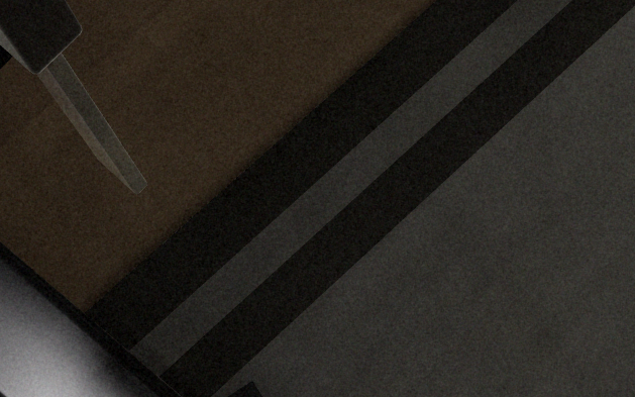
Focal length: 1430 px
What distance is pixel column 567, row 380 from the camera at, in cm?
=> about 85.3 cm
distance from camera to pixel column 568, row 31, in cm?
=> about 93.7 cm
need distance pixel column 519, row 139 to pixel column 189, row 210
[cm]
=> about 21.7 cm
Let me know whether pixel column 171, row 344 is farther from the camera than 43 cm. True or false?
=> true
